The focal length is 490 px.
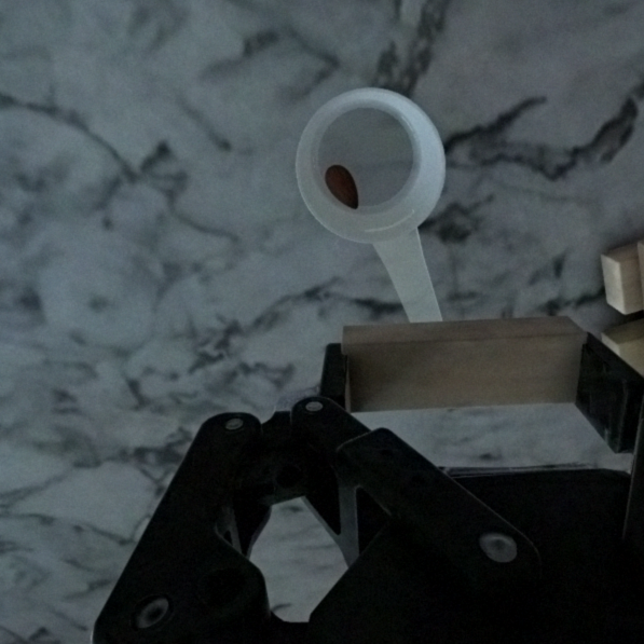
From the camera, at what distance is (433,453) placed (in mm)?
249

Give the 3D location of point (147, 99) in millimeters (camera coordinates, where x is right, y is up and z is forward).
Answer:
(-67, 86, 194)

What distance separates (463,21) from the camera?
6.97 inches

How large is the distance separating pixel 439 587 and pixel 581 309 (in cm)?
18.3

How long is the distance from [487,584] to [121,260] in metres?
0.199

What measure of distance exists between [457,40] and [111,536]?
297 millimetres

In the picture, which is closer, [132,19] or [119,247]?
[132,19]

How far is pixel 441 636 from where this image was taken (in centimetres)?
6.4

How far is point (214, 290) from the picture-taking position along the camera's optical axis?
22.2 centimetres

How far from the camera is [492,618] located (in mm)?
66

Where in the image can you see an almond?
(343, 186)

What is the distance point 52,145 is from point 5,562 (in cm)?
23.6

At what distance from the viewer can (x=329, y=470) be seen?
120mm

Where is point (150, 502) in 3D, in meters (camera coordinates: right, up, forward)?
(-0.091, -0.097, 0.269)

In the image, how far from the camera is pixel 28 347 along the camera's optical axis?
23.8 cm

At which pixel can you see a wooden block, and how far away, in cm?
(468, 353), 14.7 cm

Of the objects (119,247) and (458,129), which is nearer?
(458,129)

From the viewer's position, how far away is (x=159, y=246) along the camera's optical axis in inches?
8.50

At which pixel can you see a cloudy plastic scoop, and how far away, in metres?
[397,183], 0.199 metres

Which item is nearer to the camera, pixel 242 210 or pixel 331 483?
pixel 331 483
